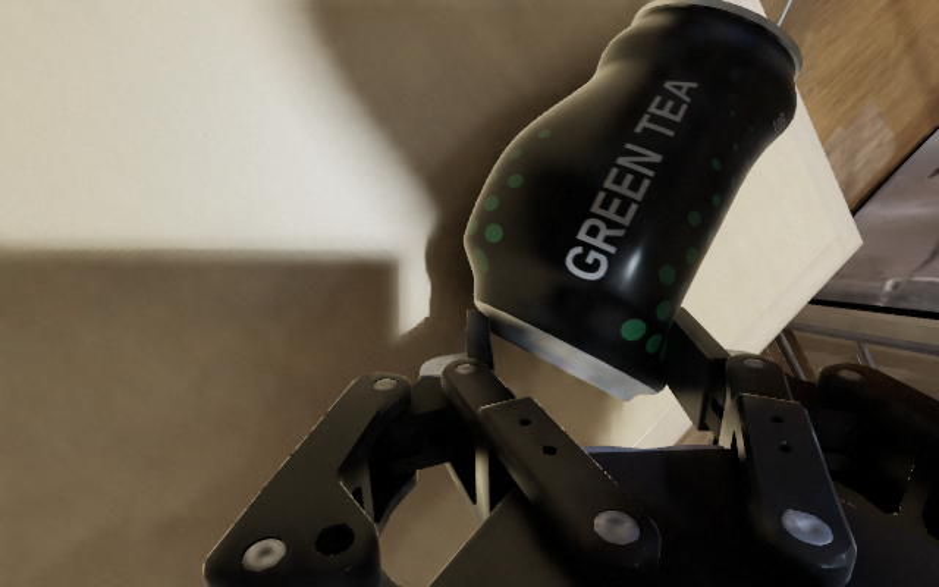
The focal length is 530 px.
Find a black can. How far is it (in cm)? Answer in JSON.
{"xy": [614, 184], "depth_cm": 12.8}
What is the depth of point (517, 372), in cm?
20.0
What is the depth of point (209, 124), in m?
0.155
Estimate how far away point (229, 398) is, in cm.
16.5
